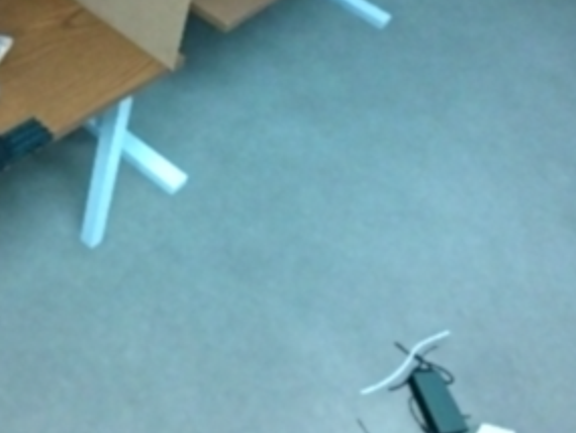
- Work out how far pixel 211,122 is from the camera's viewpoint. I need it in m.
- About 2.78 m
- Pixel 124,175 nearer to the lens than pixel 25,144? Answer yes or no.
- No
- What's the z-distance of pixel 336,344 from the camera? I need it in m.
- About 2.35 m
